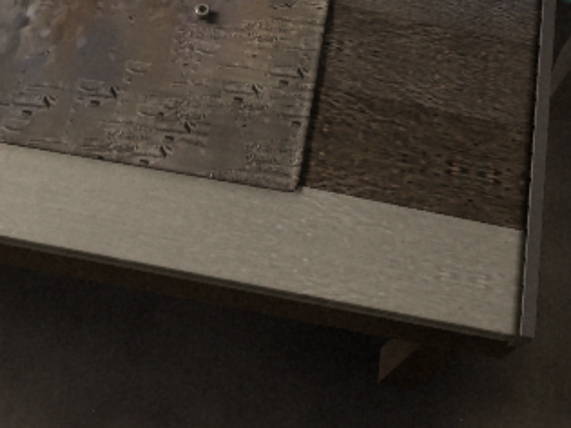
Distance of the mat at <220, 120> from the lens? Use m.
1.41 meters
Give the depth of the spot at pixel <8, 8> relative to the camera. Use m.
1.42 meters
Let me know the depth of the spot at pixel <37, 262>. Use m.
1.42 meters
Tell me the distance from the viewpoint to the spot at pixel <107, 280>. Use m.
1.44 meters
